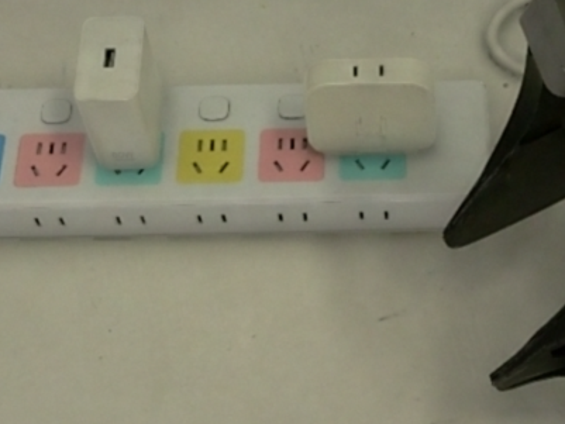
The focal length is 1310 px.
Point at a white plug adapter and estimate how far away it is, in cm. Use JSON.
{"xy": [367, 121], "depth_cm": 65.6}
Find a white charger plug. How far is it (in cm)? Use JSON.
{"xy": [113, 65], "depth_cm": 64.3}
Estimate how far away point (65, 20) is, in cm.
76.9
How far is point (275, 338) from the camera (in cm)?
66.4
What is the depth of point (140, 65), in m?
0.639
